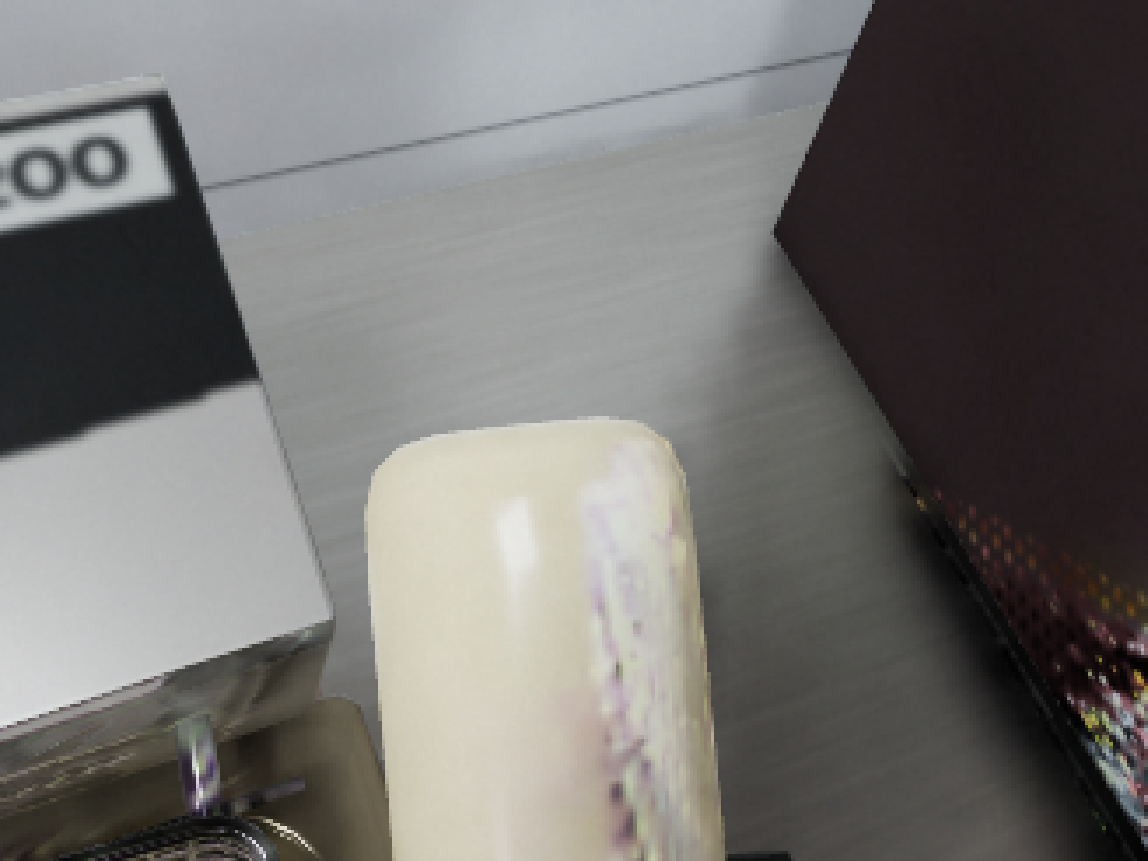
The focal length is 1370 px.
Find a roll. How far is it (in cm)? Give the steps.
Pixel: (498, 848)
Edges: (381, 716), (710, 687)
Size in pixels = sqrt((710 - 381)^2 + (716 - 687)^2) = 330 px
True size: about 3.8 cm
Depth = focal length * true size / size in pixels = 1370 * 3.8 / 330 = 15.8 cm
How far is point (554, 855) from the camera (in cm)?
14.4
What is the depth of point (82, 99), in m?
0.293
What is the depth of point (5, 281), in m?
0.275
